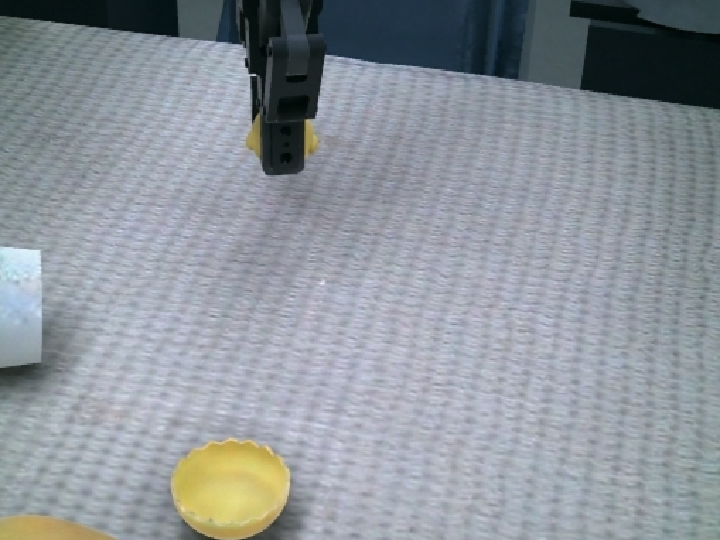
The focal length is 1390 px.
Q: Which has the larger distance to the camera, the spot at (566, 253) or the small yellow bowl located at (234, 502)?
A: spot at (566, 253)
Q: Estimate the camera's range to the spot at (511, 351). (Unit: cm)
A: 66.7
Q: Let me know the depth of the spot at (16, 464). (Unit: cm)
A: 59.5
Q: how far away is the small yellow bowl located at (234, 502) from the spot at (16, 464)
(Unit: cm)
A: 9.8
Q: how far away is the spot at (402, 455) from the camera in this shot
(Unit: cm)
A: 60.6
